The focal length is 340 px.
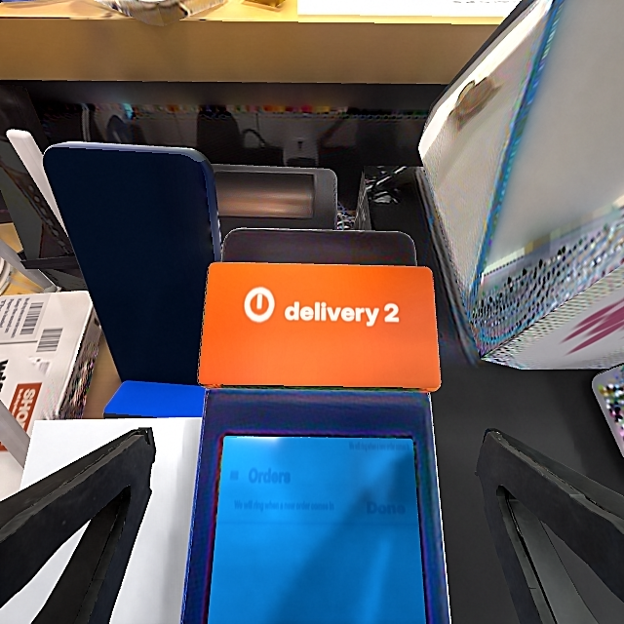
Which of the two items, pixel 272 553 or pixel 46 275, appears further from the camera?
pixel 46 275

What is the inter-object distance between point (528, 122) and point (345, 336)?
141mm

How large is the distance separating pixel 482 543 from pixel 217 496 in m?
0.14

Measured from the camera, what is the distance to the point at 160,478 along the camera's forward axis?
0.417 feet

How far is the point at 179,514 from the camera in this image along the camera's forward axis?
0.405ft

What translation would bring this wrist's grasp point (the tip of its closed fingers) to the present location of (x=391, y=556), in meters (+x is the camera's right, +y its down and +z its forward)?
(0.023, 0.036, 0.009)

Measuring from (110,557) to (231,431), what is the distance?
0.04 metres

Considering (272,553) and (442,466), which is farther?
(442,466)

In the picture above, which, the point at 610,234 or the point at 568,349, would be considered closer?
the point at 610,234

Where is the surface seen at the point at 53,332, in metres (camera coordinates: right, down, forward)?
(-0.233, 0.019, 0.308)

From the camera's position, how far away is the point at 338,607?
9.9 centimetres

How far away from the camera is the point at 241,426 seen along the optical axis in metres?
0.11

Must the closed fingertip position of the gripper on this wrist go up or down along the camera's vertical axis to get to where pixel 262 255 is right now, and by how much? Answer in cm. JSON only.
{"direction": "up", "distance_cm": 5.9}

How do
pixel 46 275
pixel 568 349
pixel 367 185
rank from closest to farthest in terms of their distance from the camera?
1. pixel 568 349
2. pixel 367 185
3. pixel 46 275

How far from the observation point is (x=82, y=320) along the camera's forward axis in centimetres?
31.6

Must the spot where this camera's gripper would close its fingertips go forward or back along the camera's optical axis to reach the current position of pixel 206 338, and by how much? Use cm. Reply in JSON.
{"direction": "forward", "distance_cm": 2.2}

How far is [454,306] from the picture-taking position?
243 millimetres

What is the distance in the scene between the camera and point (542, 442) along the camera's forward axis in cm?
19.4

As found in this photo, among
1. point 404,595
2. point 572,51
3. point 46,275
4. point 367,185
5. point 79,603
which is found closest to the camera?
point 79,603

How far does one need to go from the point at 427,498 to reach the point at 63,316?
34.3cm

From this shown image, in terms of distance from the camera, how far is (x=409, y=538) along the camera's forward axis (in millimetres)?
105

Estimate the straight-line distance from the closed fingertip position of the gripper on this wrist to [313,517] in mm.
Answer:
29

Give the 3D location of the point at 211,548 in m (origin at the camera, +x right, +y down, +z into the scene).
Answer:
(-0.030, 0.071, 0.103)

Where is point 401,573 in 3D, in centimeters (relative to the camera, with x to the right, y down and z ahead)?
(2.6, 7.8, 10.2)

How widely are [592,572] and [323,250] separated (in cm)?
19.8

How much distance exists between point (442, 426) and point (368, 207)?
18.9 centimetres

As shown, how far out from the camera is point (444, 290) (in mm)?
251
